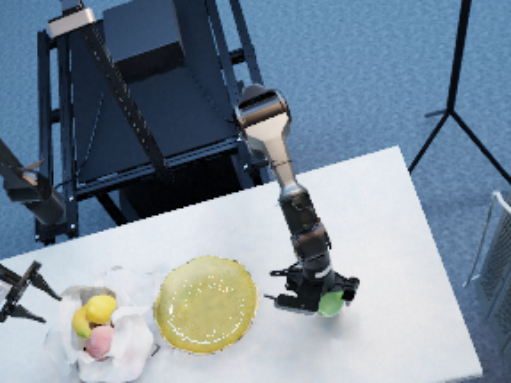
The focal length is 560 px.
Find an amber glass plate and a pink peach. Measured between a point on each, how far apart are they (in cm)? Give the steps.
Amber glass plate: at (210, 309), depth ≈ 131.4 cm
Pink peach: at (97, 350), depth ≈ 117.2 cm
Difference across the image ≈ 24.9 cm
Depth difference = 131.4 - 117.2 = 14.2 cm
Straight-line distance = √(difference across the image² + depth difference²) = √(24.9² + 14.2²) = 28.7 cm
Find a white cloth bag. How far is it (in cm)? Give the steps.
Location: (130, 357)
Opposite edges: (70, 287), (133, 379)
Apparent span = √((133 - 70)² + (379 - 287)²) = 112 px
Actual span ≈ 26.4 cm
Distance from the camera = focal length · actual span / apparent span = 560 · 26.4 / 112 = 132.0 cm
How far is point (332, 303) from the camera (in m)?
1.174
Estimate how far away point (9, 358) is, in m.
1.404
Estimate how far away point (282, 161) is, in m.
1.012
